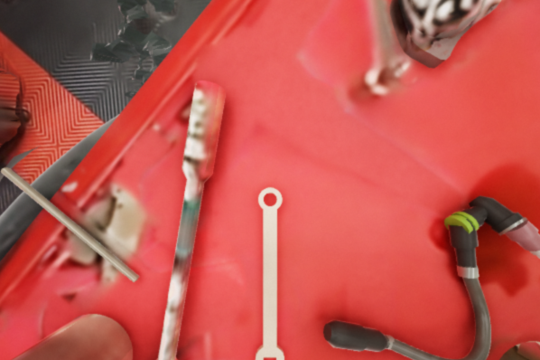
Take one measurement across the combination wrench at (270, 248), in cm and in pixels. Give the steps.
True size ≈ 13.9 cm
Opposite edges: (270, 187), (270, 357)
Size in pixels = 357 − 187 = 170 px
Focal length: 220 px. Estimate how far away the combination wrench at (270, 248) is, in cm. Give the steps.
Distance from the camera = focal length × true size / size in pixels = 220 × 13.9 / 170 = 18.0 cm
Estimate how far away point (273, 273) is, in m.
0.177
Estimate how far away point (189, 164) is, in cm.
15.5
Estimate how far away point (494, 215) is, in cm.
16.0
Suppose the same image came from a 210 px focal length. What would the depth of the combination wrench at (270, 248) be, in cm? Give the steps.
Distance from the camera = focal length × true size / size in pixels = 210 × 13.9 / 170 = 17.2 cm
